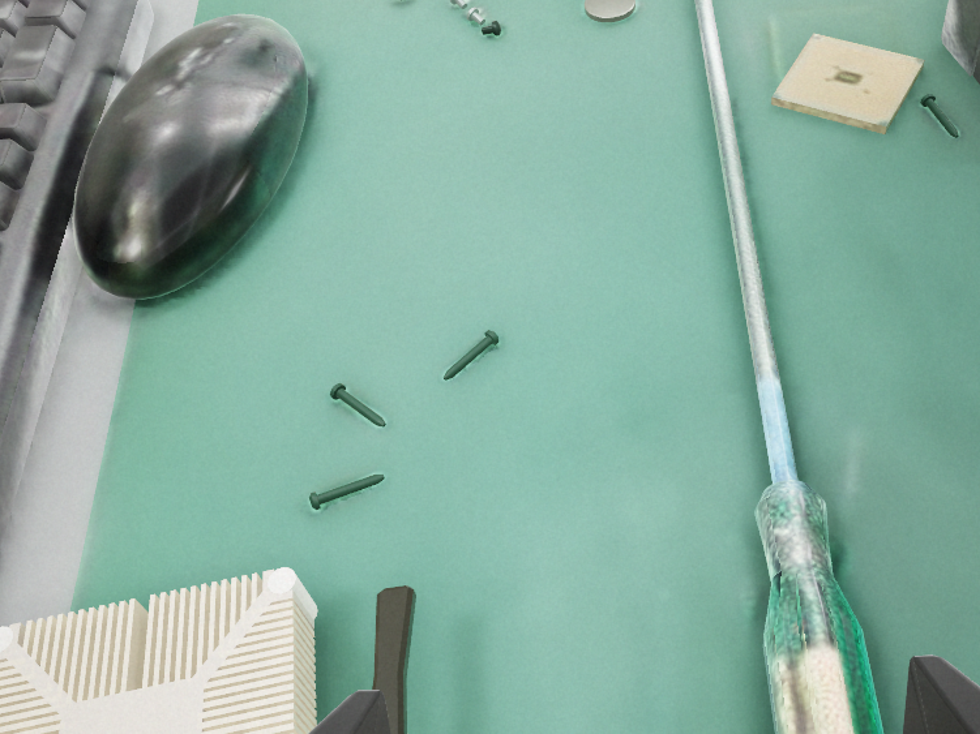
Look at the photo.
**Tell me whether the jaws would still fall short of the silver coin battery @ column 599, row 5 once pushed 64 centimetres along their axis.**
no

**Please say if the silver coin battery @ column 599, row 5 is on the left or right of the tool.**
Left.

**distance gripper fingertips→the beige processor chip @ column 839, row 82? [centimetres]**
29.2 centimetres away.

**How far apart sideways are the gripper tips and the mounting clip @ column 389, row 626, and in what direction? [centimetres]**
Probably 4.9 centimetres to the left.

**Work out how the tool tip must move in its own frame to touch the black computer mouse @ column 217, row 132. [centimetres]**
Travel 13.4 centimetres to the left, 0.4 centimetres up and 24.4 centimetres forward.

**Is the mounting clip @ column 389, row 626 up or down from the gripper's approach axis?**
In the tool frame, pointing straight at the mounting clip @ column 389, row 626 requires the gripper to move down.

